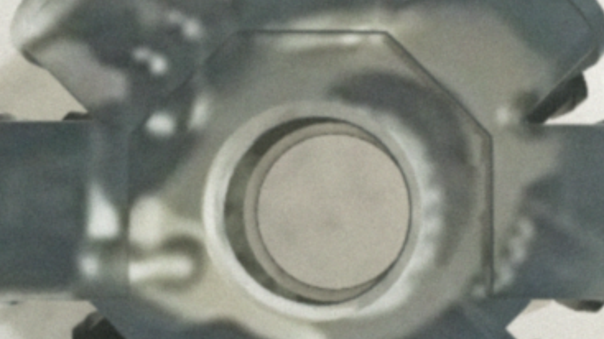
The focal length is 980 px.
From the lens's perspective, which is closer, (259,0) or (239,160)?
(259,0)

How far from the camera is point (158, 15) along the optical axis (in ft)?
0.36

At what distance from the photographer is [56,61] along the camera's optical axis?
0.360 feet

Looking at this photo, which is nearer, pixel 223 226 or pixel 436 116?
pixel 436 116

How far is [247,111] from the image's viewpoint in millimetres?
110

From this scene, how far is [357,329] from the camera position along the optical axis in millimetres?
109

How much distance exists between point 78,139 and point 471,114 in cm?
4.3

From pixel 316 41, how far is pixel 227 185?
3.2 centimetres

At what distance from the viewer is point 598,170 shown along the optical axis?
0.11m

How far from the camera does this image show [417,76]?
110mm

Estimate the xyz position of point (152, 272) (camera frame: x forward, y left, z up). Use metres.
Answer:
(0.110, 0.017, -0.011)

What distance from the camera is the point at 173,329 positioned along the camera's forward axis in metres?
0.11

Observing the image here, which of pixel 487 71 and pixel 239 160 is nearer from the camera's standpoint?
pixel 487 71

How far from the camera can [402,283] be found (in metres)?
0.11

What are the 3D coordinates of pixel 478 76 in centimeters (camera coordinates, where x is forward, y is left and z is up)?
(10.8, -1.9, 1.0)

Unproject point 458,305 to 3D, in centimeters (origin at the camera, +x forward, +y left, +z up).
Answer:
(10.9, -1.7, -1.5)

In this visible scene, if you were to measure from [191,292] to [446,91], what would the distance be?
36 mm

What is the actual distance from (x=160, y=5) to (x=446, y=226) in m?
0.04

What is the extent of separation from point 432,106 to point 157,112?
0.101 ft

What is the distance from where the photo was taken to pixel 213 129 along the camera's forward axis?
0.11m
